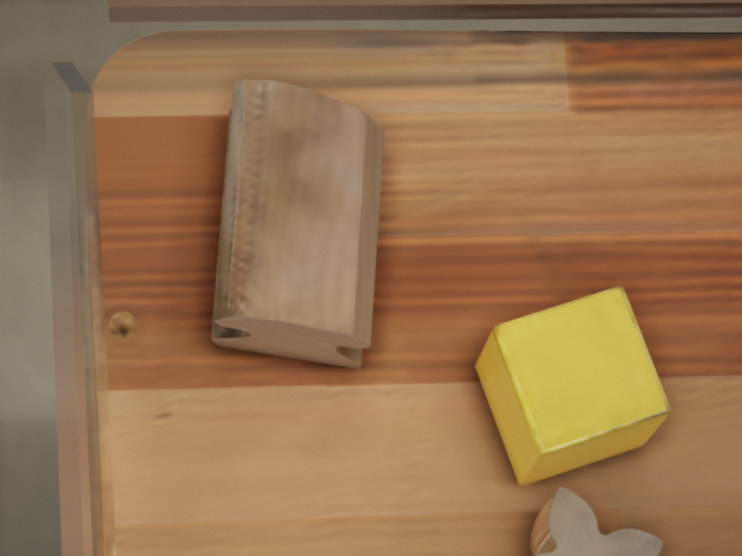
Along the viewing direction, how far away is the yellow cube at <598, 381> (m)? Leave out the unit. 0.521
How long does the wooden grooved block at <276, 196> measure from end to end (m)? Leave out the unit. 0.056
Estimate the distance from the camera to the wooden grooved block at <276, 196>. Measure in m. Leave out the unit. 0.525
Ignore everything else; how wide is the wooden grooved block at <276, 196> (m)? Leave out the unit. 0.032
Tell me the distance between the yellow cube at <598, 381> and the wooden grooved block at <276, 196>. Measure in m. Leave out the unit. 0.075
